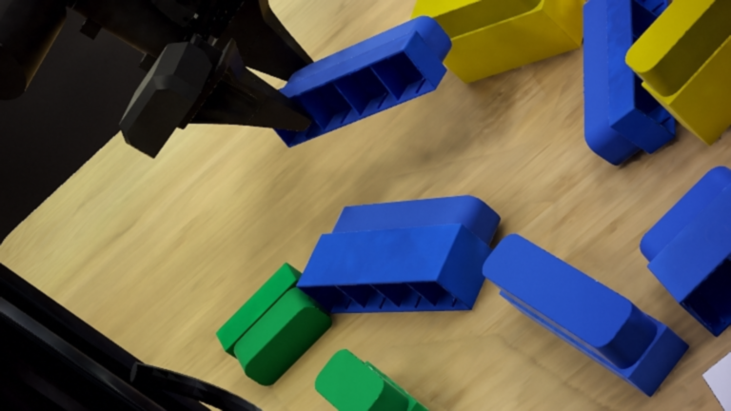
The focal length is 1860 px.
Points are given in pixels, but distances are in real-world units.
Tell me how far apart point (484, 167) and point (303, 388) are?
6.66 inches

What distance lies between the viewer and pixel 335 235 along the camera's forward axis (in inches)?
43.93

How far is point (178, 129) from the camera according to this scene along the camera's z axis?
142.7 cm

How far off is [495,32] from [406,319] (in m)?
0.18

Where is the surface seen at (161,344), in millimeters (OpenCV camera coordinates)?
(-137, 94, 1254)

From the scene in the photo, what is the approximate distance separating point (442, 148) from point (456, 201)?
0.347 feet

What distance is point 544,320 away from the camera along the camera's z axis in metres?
0.95

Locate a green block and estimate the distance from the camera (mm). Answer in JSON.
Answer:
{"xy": [265, 317], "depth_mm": 1123}

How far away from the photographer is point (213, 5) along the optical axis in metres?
1.13

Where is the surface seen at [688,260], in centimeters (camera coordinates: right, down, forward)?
(15.3, 2.6, 88.2)

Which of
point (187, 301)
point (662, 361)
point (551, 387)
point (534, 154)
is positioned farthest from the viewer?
point (187, 301)

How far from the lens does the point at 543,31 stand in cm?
110.5

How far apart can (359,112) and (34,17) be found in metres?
0.20

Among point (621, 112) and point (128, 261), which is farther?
point (128, 261)

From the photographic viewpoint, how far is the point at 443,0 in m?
1.13

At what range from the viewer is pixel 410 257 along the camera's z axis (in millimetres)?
1046

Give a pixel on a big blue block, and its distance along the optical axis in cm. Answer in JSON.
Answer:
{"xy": [424, 248], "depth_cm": 104.2}

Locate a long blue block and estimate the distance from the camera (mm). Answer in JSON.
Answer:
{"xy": [411, 63], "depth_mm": 1101}

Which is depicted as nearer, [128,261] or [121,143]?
[128,261]

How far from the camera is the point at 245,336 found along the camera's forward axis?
1.13m
